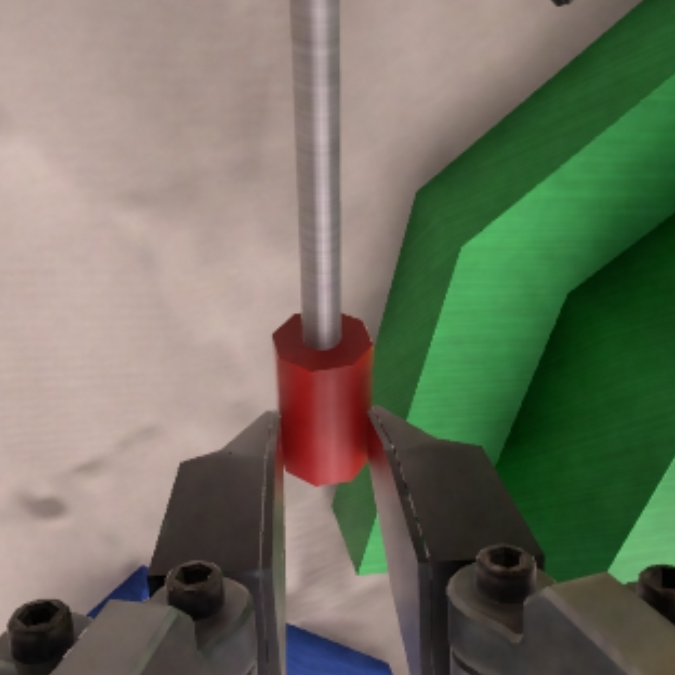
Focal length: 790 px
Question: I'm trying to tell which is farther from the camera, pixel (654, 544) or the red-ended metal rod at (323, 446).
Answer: pixel (654, 544)

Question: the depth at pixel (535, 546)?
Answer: approximately 8.0 centimetres

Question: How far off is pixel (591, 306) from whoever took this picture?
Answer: approximately 15.7 centimetres

